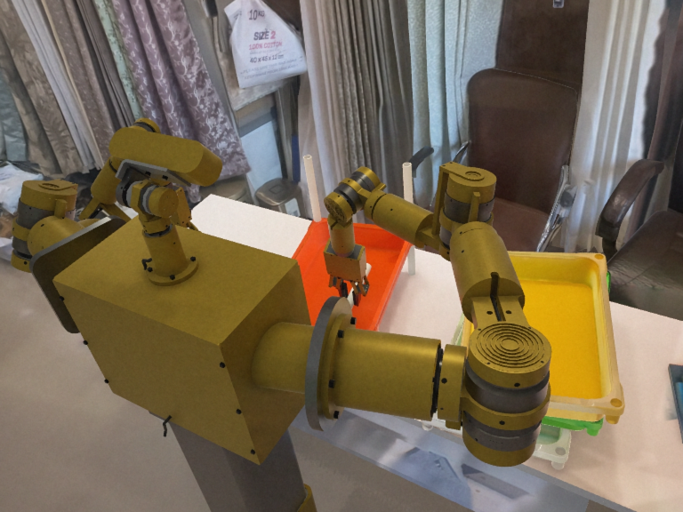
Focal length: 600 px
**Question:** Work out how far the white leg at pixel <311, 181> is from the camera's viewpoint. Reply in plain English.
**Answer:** I'd estimate 1.64 m.

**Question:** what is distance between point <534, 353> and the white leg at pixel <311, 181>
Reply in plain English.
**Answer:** Around 1.05 m.

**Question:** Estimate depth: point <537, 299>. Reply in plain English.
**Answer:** The depth is 1.41 m.

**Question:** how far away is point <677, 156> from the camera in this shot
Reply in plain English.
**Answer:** Its depth is about 2.09 m.

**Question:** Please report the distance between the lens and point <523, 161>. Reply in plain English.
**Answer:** Roughly 2.39 m from the viewpoint.

